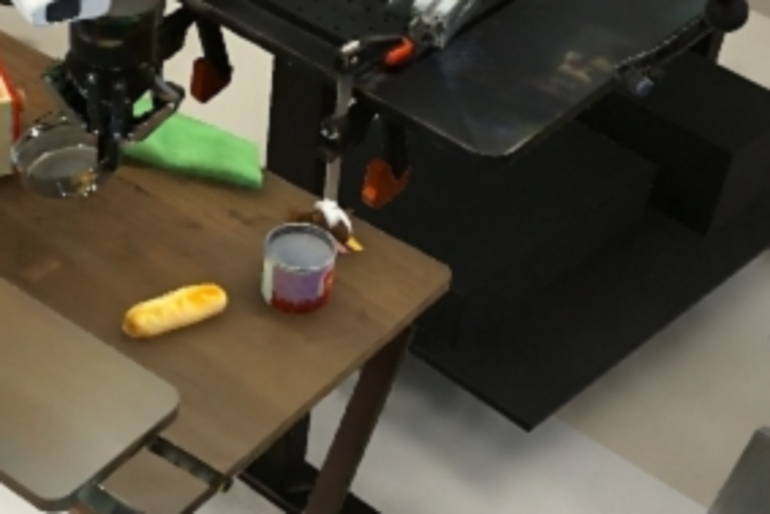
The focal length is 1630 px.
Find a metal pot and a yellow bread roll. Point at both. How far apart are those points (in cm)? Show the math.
Metal pot: at (74, 169), depth ≈ 152.4 cm
Yellow bread roll: at (153, 311), depth ≈ 145.2 cm
Difference across the image ≈ 15.5 cm
Depth difference = 152.4 - 145.2 = 7.2 cm
Total distance = √(difference across the image² + depth difference²) = √(15.5² + 7.2²) = 17.1 cm
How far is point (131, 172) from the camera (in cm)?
163.3
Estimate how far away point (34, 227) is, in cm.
156.6
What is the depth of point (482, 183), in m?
2.376
